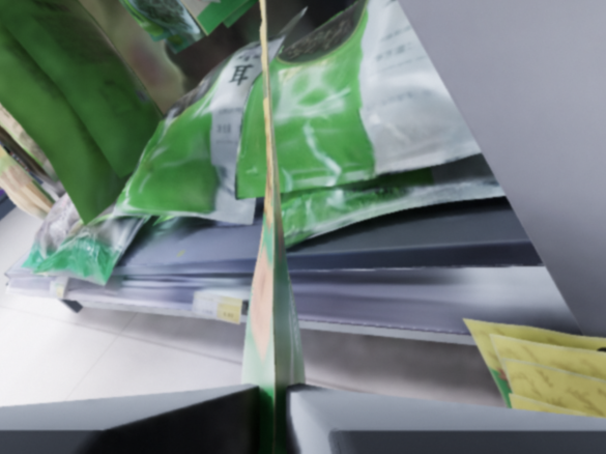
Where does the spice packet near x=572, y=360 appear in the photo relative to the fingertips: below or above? above
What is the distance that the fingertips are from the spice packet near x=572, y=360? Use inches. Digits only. 6.6
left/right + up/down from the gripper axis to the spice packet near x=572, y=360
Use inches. right by 4.8, down by 1.2
